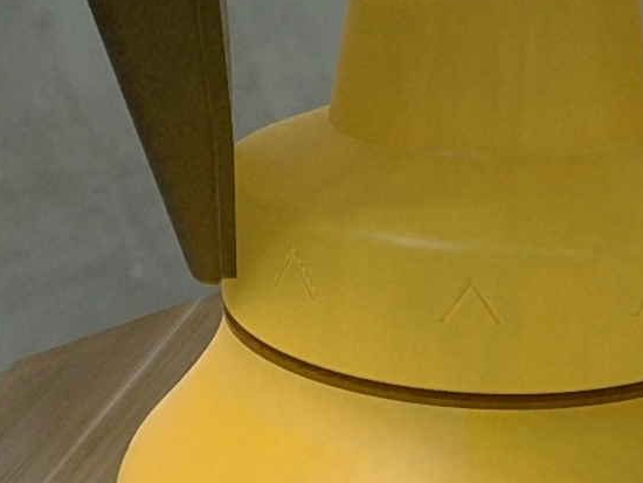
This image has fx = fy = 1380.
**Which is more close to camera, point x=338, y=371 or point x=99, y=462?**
Point x=338, y=371.

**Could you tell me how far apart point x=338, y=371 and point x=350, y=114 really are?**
18 millimeters.

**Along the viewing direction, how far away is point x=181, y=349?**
793 millimeters.

